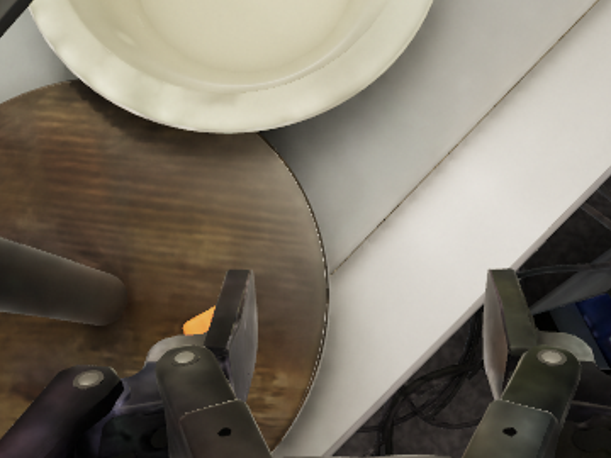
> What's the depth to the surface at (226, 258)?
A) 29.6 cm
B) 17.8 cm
A) 29.6 cm
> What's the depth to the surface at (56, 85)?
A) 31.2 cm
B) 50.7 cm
A) 31.2 cm
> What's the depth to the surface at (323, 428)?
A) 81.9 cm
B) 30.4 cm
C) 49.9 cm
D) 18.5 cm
B) 30.4 cm
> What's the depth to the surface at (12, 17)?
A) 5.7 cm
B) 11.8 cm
B) 11.8 cm
